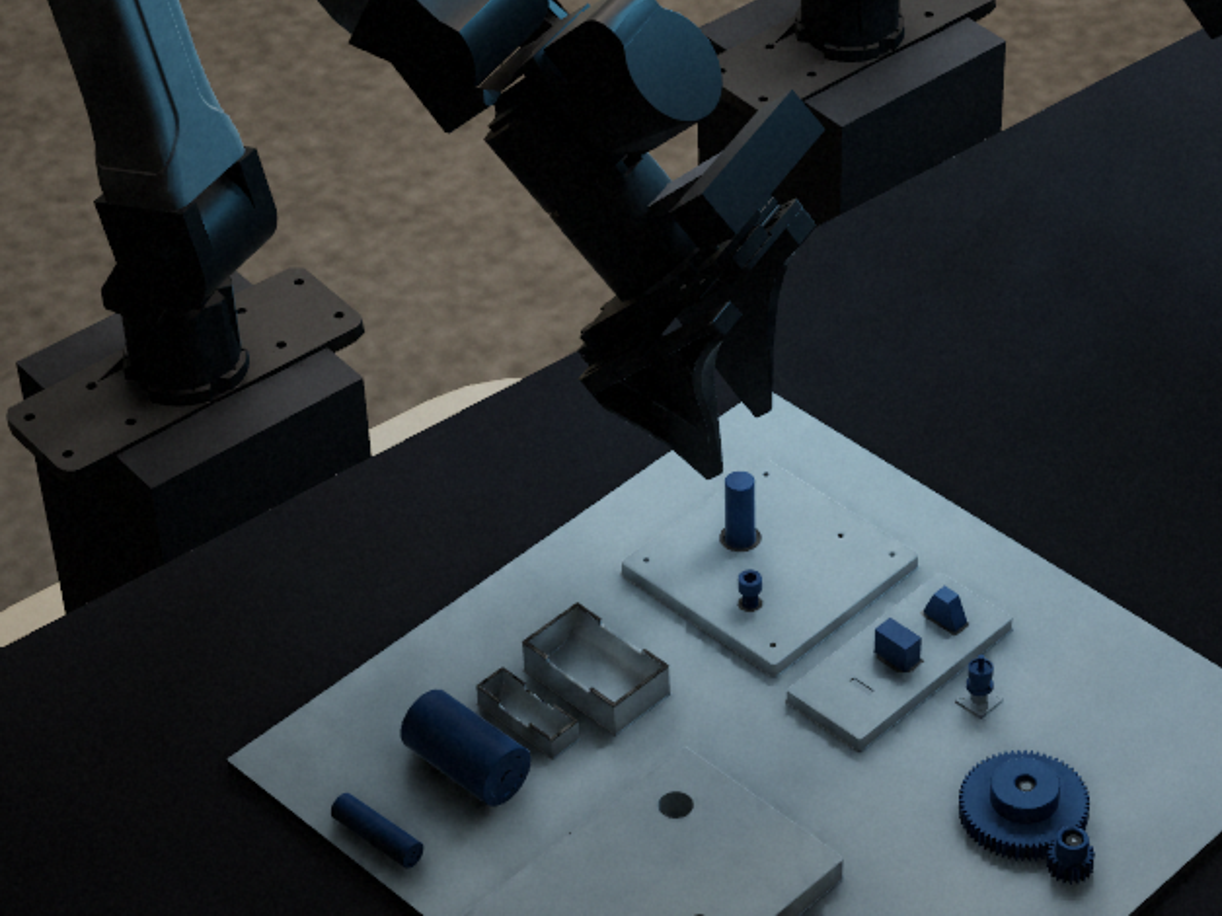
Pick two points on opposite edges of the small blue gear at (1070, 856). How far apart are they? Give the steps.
Actual size: about 2.7 cm
Edge pixels: (1070, 826), (1070, 884)
Size in the image = 884 - 826 = 58 px
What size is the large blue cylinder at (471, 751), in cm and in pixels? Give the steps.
Actual size: about 6.6 cm
Edge pixels: (410, 707), (521, 787)
Size in the image = sqrt((521 - 410)^2 + (787 - 707)^2) = 137 px
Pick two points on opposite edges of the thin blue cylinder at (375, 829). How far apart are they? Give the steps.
Actual size: about 5.1 cm
Edge pixels: (334, 801), (419, 859)
Size in the image = sqrt((419 - 334)^2 + (859 - 801)^2) = 103 px
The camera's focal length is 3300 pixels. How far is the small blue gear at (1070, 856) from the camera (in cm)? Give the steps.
Depth = focal length * actual size / size in the image = 3300 * 2.7 / 58 = 153.6 cm
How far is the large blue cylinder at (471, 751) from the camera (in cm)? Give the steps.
Depth = focal length * actual size / size in the image = 3300 * 6.6 / 137 = 159.0 cm
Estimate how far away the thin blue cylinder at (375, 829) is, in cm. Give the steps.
Depth = focal length * actual size / size in the image = 3300 * 5.1 / 103 = 163.4 cm
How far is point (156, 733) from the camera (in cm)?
164.0
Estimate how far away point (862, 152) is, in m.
2.055
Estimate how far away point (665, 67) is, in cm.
152.5
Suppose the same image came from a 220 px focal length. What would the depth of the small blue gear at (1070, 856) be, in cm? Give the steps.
Depth = focal length * actual size / size in the image = 220 * 2.7 / 58 = 10.2 cm
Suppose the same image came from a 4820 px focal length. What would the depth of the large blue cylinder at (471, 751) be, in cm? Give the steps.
Depth = focal length * actual size / size in the image = 4820 * 6.6 / 137 = 232.2 cm
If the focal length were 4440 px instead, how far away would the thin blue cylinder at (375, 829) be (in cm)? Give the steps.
Depth = focal length * actual size / size in the image = 4440 * 5.1 / 103 = 219.8 cm
